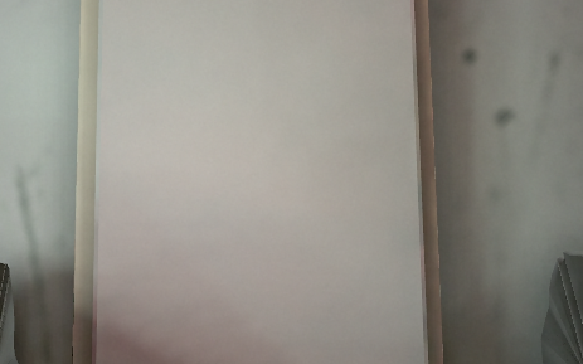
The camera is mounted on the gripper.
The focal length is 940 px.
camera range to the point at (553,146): 11 cm.
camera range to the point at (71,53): 10 cm.
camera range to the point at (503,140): 11 cm.
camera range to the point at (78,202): 8 cm.
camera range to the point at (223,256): 8 cm.
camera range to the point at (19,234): 10 cm.
